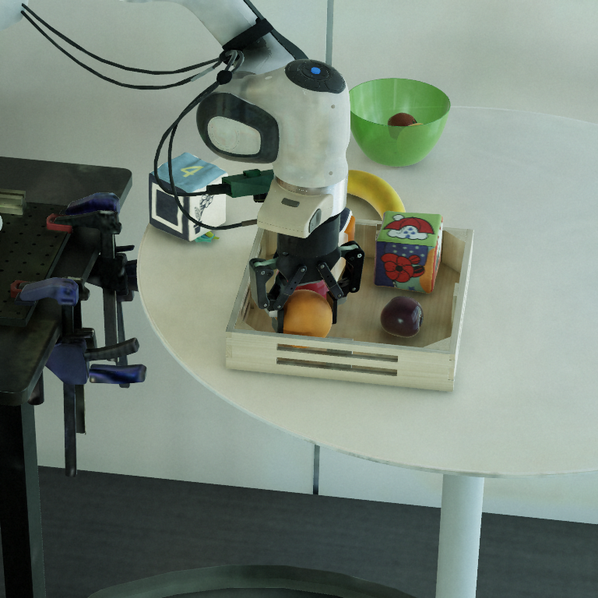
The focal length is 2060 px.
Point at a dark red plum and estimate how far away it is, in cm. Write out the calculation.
Position in the image: (402, 322)
Endpoints: (382, 309), (422, 323)
Span in pixels = √((422 - 382)² + (323 - 309)²) = 42 px
Actual span ≈ 5.4 cm
Distance from the camera = focal length × actual span / span in pixels = 2060 × 5.4 / 42 = 264.9 cm
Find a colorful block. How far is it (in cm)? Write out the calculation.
Position in the image: (398, 234)
Endpoints: (405, 289), (410, 212)
Span in pixels = √((410 - 405)² + (289 - 212)²) = 77 px
Actual span ≈ 10.1 cm
Distance from the camera = focal length × actual span / span in pixels = 2060 × 10.1 / 77 = 270.2 cm
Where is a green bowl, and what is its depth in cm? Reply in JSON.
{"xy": [403, 150], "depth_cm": 293.5}
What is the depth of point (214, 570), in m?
2.246
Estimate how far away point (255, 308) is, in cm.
264.8
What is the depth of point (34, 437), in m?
3.050
